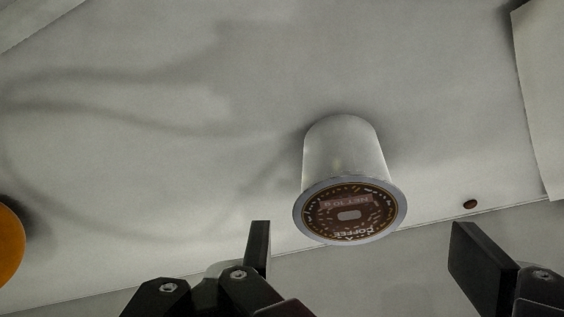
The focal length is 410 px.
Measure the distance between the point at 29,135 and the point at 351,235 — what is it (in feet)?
0.564

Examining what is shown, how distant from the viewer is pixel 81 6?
162 millimetres

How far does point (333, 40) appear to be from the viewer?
172mm

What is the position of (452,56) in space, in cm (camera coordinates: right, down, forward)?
(7.4, -4.4, 17.6)

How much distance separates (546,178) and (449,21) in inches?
4.77

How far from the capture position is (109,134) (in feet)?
0.691

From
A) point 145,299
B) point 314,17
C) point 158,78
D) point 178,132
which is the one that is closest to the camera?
point 145,299

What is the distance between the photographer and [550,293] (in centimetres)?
10.4

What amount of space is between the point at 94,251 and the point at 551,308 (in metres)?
0.279

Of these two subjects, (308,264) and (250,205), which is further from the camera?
(308,264)

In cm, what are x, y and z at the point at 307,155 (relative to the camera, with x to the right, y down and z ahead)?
(1.2, -0.1, 19.1)

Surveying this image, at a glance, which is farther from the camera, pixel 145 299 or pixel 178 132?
pixel 178 132

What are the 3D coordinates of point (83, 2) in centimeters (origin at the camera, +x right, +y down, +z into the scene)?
(-7.9, -6.2, 16.1)

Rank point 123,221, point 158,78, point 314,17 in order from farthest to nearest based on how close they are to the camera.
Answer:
1. point 123,221
2. point 158,78
3. point 314,17

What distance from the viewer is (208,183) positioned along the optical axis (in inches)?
9.32

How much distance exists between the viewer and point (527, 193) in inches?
9.44

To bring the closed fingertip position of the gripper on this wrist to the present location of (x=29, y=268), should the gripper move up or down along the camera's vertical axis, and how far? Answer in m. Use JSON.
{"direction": "down", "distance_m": 0.051}

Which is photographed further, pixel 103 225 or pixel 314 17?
pixel 103 225

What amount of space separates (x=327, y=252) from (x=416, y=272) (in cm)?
5.9

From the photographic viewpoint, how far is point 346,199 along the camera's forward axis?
0.557 ft

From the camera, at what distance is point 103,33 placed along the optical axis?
0.559ft

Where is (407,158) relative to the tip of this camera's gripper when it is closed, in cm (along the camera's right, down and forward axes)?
(3.7, -3.2, 5.3)

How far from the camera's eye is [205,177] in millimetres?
233

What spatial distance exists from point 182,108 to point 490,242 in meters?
0.143

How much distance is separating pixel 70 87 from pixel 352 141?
0.435ft

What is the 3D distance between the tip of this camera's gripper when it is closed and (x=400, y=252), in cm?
10.2

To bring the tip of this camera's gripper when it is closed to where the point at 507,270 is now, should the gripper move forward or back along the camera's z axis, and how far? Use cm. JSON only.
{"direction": "back", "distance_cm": 4.7}
